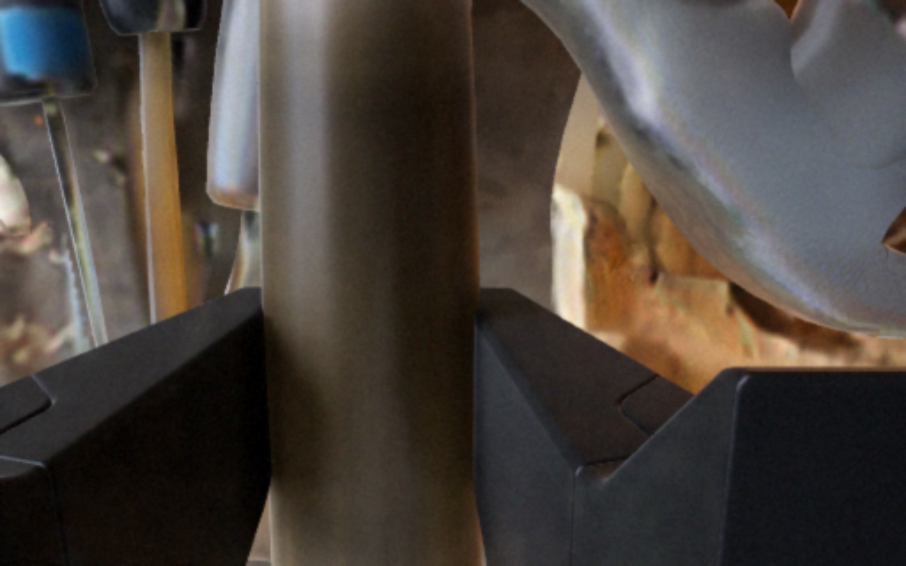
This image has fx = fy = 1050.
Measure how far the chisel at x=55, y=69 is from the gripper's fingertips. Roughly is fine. 15 centimeters
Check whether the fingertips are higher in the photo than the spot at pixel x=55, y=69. no
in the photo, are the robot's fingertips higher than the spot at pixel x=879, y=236 no
